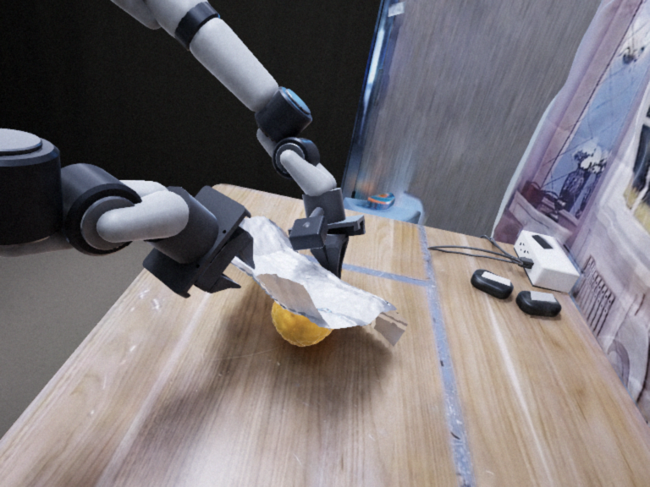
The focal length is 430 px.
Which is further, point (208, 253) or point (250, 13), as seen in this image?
point (250, 13)

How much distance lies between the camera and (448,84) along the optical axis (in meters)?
1.898

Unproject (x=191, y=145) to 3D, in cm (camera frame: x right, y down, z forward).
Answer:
(-67.7, -49.6, 216.9)

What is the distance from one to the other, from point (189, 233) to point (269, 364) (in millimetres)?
244

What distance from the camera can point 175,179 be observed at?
2.287 metres

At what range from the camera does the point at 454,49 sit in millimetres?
1824

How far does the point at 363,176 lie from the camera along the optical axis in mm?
2178

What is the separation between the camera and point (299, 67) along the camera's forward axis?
1.910 m

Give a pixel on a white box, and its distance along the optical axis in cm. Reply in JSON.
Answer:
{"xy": [552, 277], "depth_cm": 78.9}

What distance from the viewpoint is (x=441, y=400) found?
0.543m

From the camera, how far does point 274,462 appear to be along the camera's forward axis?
0.439 meters

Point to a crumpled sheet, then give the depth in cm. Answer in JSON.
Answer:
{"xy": [296, 278], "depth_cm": 55.2}

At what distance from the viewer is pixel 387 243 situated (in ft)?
2.779

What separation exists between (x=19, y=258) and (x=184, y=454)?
1.863m

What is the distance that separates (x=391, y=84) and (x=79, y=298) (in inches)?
63.44

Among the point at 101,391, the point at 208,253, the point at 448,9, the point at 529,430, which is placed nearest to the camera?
the point at 208,253

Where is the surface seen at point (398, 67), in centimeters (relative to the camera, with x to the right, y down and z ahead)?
(32.4, -78.2, 189.3)

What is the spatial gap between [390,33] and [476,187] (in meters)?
0.830

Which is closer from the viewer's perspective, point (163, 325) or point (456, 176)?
point (163, 325)
